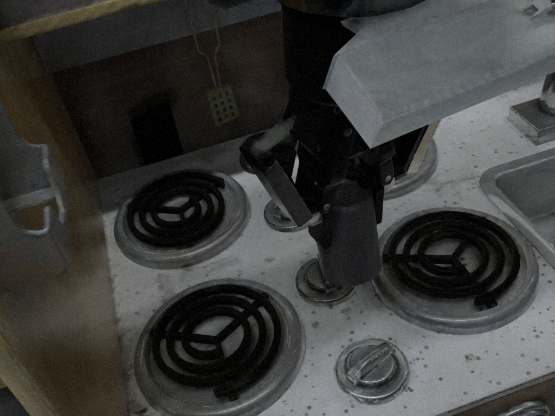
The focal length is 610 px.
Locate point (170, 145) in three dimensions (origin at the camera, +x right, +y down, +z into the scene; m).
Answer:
(-0.118, -0.069, 0.678)

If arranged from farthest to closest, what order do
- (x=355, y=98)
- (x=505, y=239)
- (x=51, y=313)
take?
(x=505, y=239) → (x=51, y=313) → (x=355, y=98)

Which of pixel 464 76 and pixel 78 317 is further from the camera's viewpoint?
pixel 78 317

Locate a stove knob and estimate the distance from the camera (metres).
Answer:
(367, 361), 0.434 metres

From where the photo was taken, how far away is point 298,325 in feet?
1.570

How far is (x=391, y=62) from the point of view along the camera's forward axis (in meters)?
0.245

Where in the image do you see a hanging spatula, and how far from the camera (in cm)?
(215, 92), 58.7 cm

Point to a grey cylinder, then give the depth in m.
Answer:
(357, 247), 0.416 m

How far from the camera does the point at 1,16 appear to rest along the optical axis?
396mm

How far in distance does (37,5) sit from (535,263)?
1.356 feet

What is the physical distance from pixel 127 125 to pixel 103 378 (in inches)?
12.32

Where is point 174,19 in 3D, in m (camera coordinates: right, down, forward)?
(-0.095, -0.174, 0.566)

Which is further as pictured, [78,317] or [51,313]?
[78,317]

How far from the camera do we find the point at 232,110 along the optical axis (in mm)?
606

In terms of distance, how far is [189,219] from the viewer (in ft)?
1.899

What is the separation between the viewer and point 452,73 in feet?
0.809

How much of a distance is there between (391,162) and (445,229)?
0.528ft

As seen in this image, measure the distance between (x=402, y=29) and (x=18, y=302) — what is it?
214 millimetres

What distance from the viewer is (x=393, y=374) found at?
437 mm

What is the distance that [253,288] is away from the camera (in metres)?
0.512
